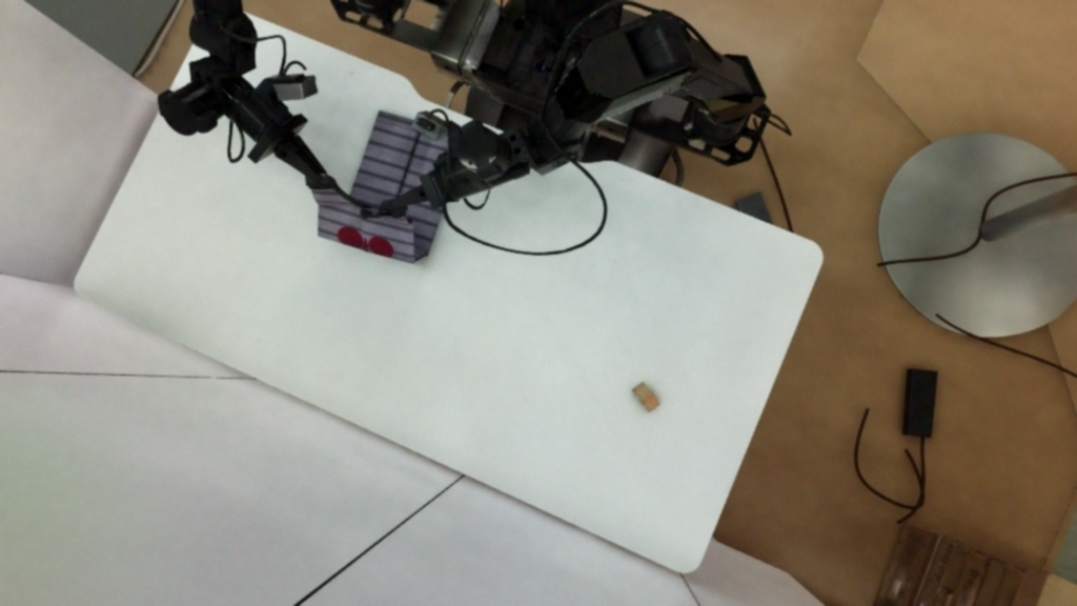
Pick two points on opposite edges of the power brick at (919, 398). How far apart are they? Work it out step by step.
Actual span: about 17.6 cm
Edge pixels: (916, 436), (922, 369)
Span in the image = sqrt((922 - 916)^2 + (436 - 369)^2) = 67 px
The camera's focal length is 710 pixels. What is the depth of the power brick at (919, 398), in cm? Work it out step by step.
Distance = focal length * actual span / span in the image = 710 * 17.6 / 67 = 186.5 cm
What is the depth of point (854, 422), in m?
1.889
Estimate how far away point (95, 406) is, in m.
0.708
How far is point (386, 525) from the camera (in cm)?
74.3
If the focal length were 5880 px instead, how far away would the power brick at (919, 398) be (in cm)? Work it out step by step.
Distance = focal length * actual span / span in the image = 5880 * 17.6 / 67 = 1544.6 cm
